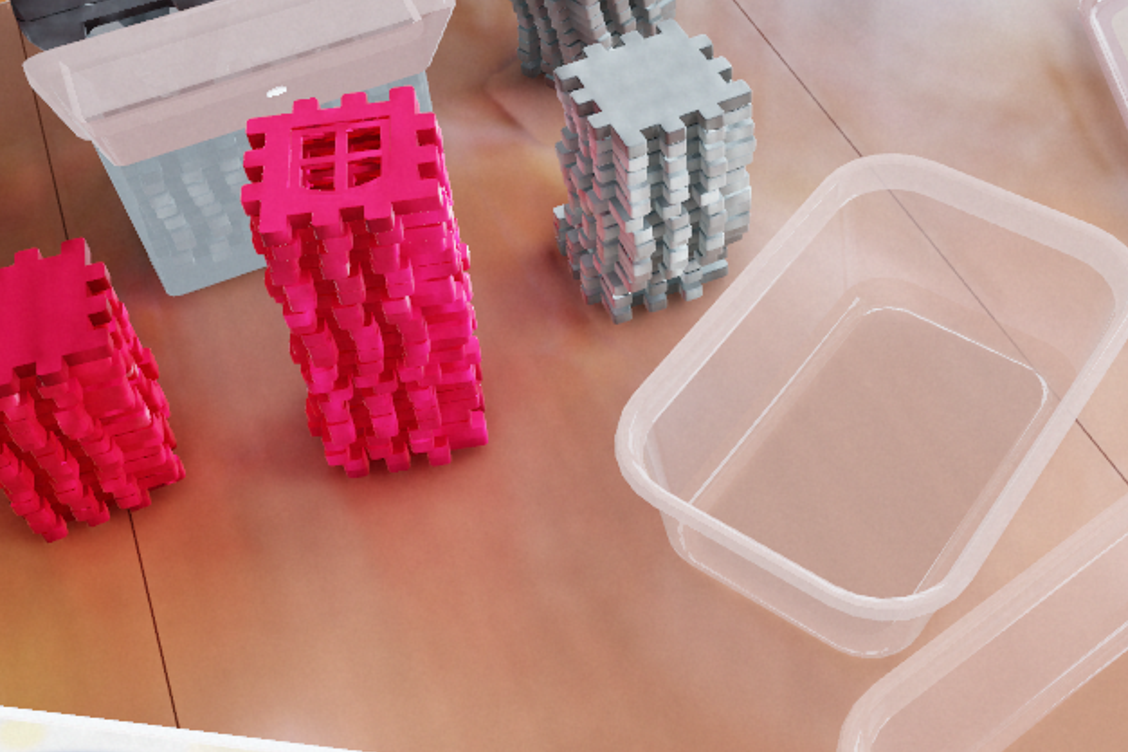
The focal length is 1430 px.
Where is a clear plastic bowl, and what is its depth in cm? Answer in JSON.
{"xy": [849, 484], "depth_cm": 46.7}
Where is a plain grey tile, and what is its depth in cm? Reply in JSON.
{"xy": [631, 74], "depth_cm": 47.7}
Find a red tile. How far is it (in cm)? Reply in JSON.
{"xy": [114, 386], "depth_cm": 42.3}
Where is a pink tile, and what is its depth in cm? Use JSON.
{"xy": [427, 246], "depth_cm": 39.9}
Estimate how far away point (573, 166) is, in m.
0.492
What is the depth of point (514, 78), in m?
0.617
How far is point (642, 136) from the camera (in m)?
0.457
